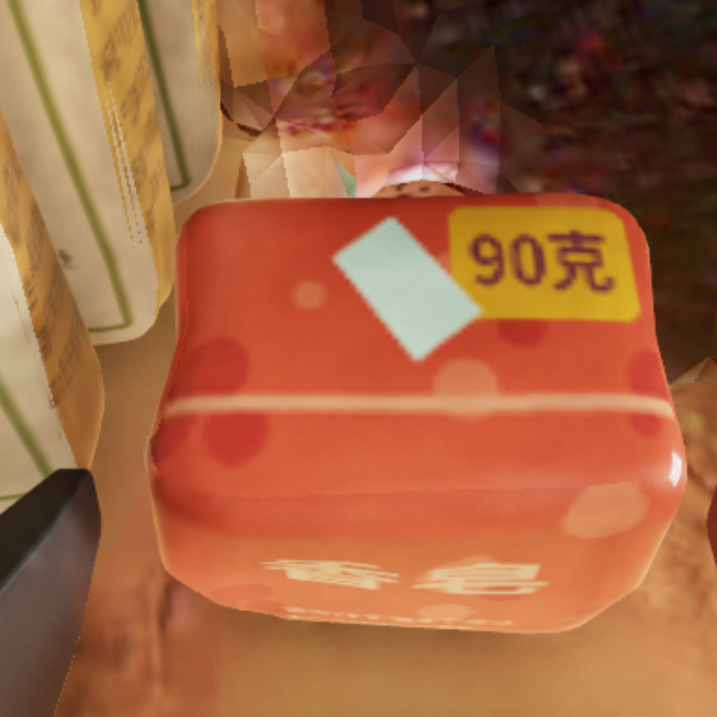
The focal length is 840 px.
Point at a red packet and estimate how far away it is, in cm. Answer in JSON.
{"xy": [529, 471], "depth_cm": 9.5}
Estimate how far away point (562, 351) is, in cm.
10.2
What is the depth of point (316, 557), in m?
0.107
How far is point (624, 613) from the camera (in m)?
0.145
